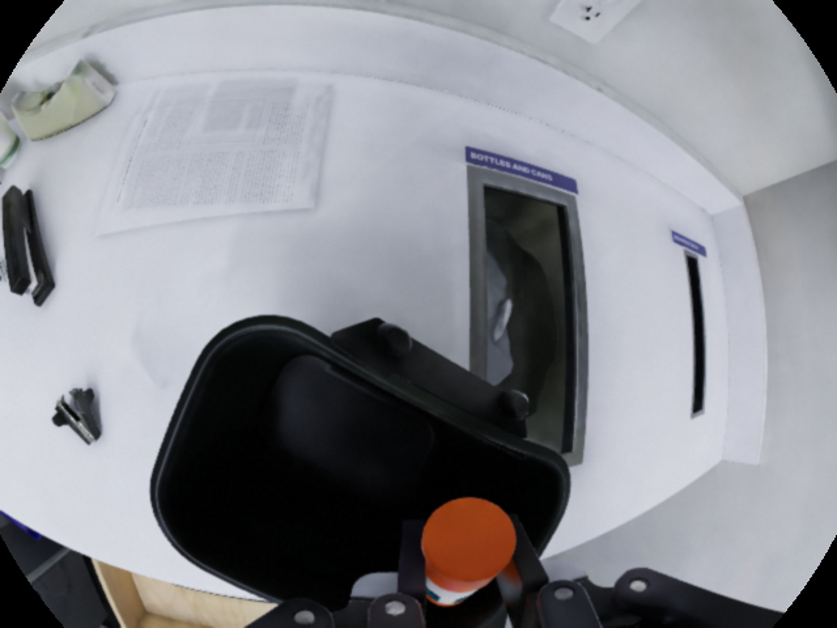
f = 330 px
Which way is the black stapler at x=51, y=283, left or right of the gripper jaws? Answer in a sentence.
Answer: The side of the gripper that the black stapler at x=51, y=283 is on is the left.
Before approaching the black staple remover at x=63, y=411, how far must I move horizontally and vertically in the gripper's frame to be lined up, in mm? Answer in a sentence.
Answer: The sideways and vertical offset from the gripper's axis to the black staple remover at x=63, y=411 is 356 mm left and 11 mm down.
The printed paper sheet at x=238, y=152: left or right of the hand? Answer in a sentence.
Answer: The side of the gripper that the printed paper sheet at x=238, y=152 is on is the left.
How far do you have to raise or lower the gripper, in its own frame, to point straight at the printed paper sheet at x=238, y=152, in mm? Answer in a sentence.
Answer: The TCP, moving up or down in the tool frame to center on the printed paper sheet at x=238, y=152, needs to go 252 mm up.
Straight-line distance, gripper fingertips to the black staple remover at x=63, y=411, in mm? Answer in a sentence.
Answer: Distance from the claw tips to the black staple remover at x=63, y=411 is estimated at 364 mm.
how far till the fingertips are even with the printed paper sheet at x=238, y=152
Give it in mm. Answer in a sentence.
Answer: The approach depth from the fingertips to the printed paper sheet at x=238, y=152 is about 165 mm.
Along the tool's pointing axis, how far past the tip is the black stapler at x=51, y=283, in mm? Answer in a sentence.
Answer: The along-axis distance from the fingertips to the black stapler at x=51, y=283 works out to 86 mm.
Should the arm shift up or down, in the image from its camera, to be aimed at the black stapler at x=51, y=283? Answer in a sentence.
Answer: Judging by the wrist camera, the tool tip reaches alignment with the black stapler at x=51, y=283 by moving up.
